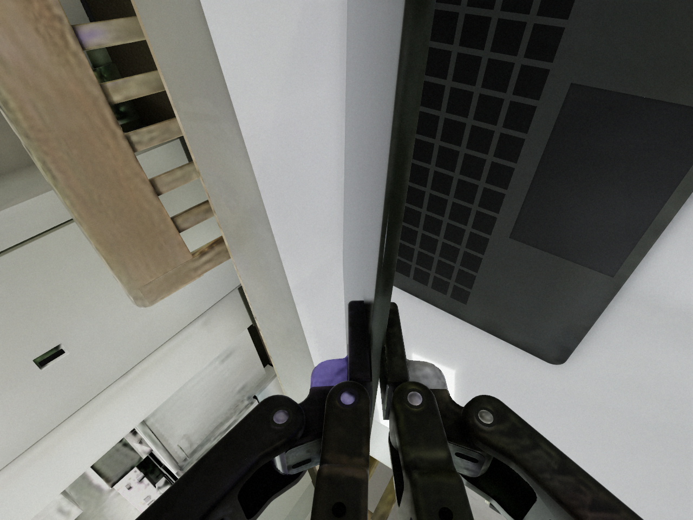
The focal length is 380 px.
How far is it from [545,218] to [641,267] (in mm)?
65

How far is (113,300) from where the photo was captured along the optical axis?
165.9 cm

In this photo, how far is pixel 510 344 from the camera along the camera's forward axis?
1.103 ft

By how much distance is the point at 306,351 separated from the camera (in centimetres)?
60.8

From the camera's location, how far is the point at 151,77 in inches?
19.46

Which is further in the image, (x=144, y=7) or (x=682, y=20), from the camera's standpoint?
(x=144, y=7)

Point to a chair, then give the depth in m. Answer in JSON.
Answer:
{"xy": [34, 34], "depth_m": 0.402}

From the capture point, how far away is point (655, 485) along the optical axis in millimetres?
325

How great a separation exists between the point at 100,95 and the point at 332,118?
32.8cm

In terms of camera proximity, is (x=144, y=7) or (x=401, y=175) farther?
(x=144, y=7)

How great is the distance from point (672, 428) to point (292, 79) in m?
0.404

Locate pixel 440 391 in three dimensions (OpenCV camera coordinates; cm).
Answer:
(2.9, 4.0, 11.5)

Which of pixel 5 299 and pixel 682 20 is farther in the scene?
pixel 5 299

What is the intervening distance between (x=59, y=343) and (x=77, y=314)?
12.7 centimetres

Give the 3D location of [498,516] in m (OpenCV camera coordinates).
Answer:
(0.215, 0.362, 0.533)

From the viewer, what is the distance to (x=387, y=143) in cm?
8.0

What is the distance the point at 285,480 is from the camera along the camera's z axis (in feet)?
0.362

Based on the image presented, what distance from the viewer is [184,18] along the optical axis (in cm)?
35.8
